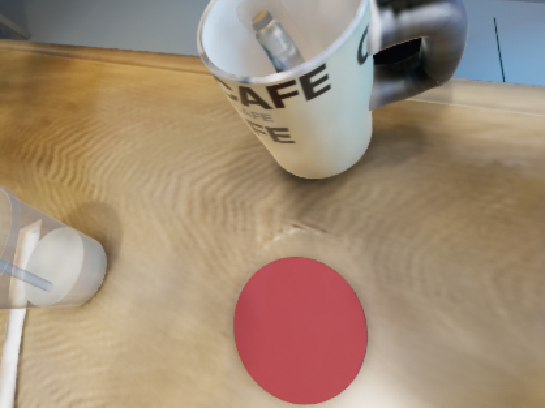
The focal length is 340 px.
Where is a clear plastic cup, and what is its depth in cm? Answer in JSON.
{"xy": [18, 266], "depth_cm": 22.8}
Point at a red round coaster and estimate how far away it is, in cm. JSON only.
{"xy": [279, 329], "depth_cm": 22.9}
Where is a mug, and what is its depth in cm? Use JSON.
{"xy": [300, 117], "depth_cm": 18.4}
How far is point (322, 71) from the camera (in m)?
0.158
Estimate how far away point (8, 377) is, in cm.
30.0
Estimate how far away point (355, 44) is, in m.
0.159
